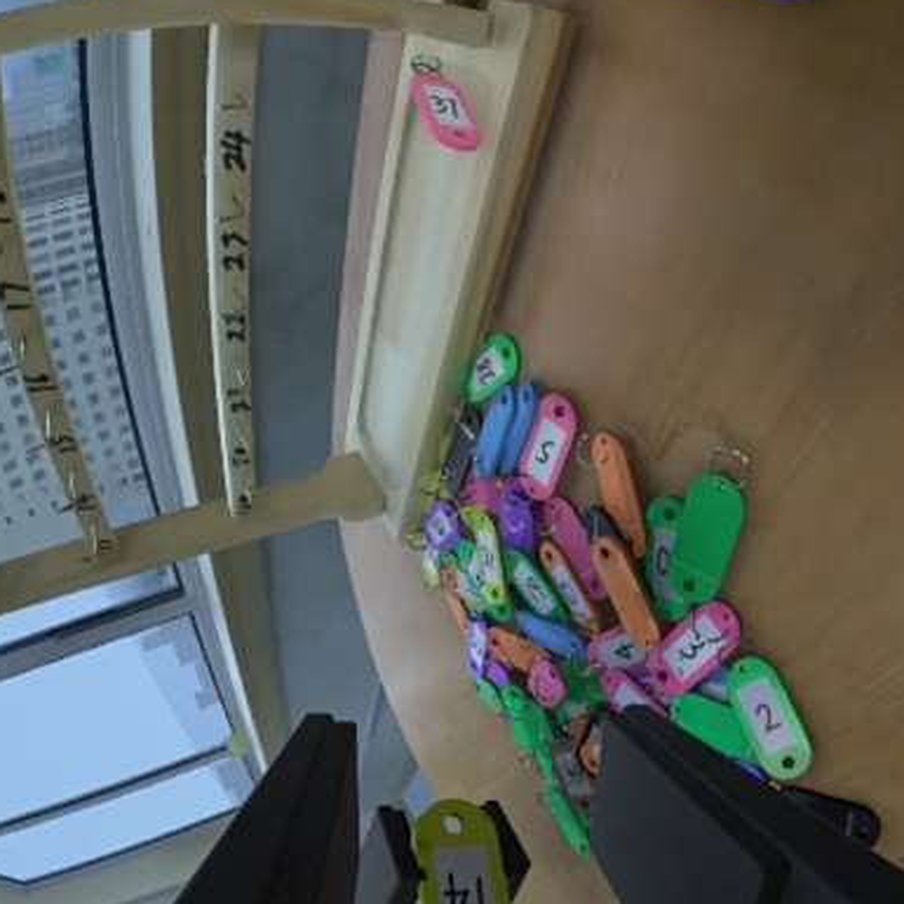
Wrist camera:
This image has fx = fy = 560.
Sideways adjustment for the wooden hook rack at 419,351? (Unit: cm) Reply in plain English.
The lateral offset of the wooden hook rack at 419,351 from the gripper fingertips is 0.2 cm left.
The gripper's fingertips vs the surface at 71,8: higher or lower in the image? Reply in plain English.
In the image, the gripper's fingertips appear lower than the surface at 71,8.
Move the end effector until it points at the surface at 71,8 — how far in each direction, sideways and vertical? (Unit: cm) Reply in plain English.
The planar move that aligns the end effector with the surface at 71,8 is 10.5 cm left and 18.6 cm up.
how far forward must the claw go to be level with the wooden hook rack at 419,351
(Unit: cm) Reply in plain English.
The fingertips would come level with the wooden hook rack at 419,351 after a forward move of 20.6 cm.
